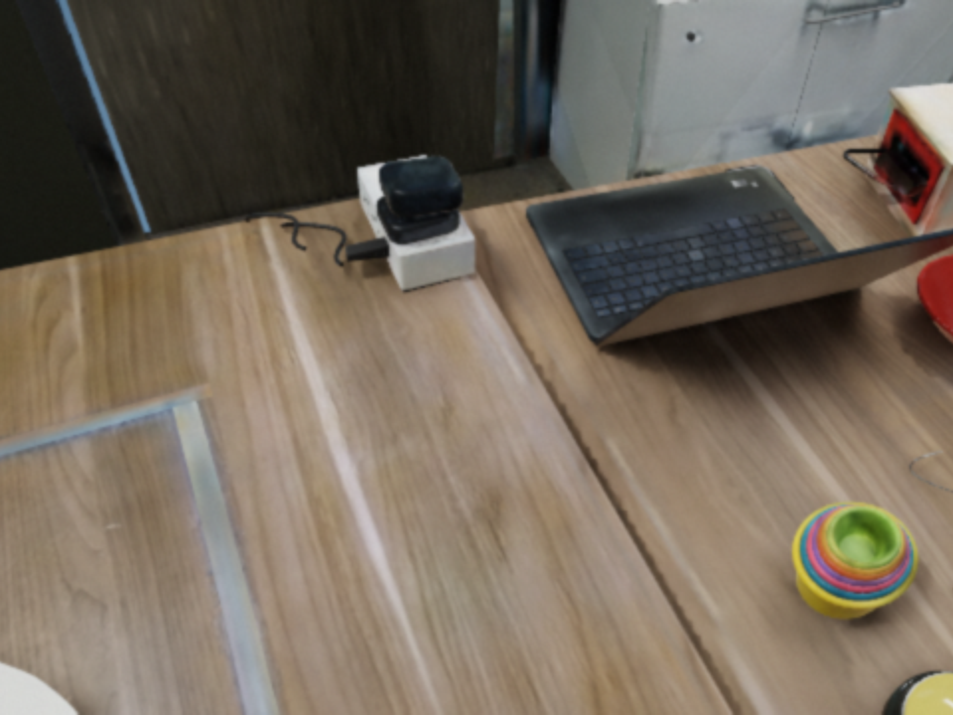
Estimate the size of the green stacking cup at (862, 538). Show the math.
Physical size ≈ 5.7 cm
Edges: (825, 538), (900, 538)
Size in pixels = 900 - 825 = 75 px
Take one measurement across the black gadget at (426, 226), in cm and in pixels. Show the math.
Physical size ≈ 6.6 cm
Edges: (379, 218), (454, 231)
Size in pixels = sqrt((454 - 379)^2 + (231 - 218)^2) = 76 px
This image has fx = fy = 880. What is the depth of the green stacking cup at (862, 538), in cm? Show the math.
Depth = focal length * physical size / size in pixels = 880 * 5.7 / 75 = 66.9 cm
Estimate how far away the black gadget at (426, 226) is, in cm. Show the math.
Depth = focal length * physical size / size in pixels = 880 * 6.6 / 76 = 76.4 cm
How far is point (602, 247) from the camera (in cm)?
94.2
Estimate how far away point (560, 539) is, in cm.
64.5
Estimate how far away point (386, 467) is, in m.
0.676
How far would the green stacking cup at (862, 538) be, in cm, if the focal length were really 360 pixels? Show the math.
Depth = focal length * physical size / size in pixels = 360 * 5.7 / 75 = 27.4 cm
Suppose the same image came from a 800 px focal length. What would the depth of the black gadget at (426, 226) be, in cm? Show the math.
Depth = focal length * physical size / size in pixels = 800 * 6.6 / 76 = 69.5 cm
